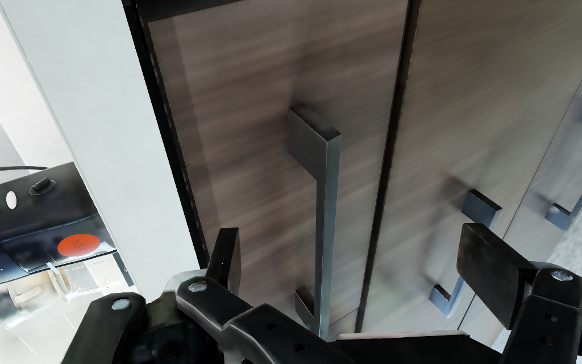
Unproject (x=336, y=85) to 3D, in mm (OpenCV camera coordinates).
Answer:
(28, -59, 246)

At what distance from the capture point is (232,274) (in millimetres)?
126

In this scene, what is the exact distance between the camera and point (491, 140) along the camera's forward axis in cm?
40.6

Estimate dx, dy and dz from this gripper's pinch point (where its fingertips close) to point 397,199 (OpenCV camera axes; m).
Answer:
(0.074, -0.006, 0.195)

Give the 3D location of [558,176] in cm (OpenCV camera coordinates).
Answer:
(40.7, -0.9, 61.4)

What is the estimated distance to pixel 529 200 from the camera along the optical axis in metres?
0.600

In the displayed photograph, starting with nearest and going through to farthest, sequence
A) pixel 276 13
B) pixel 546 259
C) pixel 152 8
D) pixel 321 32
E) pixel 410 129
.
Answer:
pixel 152 8
pixel 276 13
pixel 321 32
pixel 410 129
pixel 546 259

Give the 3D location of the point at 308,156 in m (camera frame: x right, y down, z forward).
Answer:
(0.010, -0.015, 0.234)

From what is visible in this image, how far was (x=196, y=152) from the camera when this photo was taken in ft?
0.711

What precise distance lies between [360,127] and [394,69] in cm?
4.4

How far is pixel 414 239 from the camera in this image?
43.7 centimetres

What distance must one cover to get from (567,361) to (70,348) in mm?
100

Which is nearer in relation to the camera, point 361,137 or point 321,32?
point 321,32

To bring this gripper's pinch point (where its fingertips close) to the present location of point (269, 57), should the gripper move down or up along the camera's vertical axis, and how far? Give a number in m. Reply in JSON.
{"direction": "up", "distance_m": 0.087}

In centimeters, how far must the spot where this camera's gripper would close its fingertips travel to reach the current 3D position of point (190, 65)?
10.4

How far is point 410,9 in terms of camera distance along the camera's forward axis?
248 millimetres

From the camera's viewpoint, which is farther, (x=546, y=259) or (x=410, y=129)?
(x=546, y=259)

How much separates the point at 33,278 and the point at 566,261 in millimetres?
1162

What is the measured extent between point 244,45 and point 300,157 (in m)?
0.076

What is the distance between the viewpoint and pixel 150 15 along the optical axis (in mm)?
167

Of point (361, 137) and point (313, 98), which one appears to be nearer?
point (313, 98)

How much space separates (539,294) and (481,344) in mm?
24

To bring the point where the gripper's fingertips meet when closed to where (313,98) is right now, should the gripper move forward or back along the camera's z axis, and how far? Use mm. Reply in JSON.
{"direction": "forward", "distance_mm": 72}

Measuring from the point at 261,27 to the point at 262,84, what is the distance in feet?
0.098

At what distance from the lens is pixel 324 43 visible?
22.2 centimetres

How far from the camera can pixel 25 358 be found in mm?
1025

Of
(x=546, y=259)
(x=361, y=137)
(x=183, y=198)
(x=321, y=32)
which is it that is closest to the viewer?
(x=321, y=32)
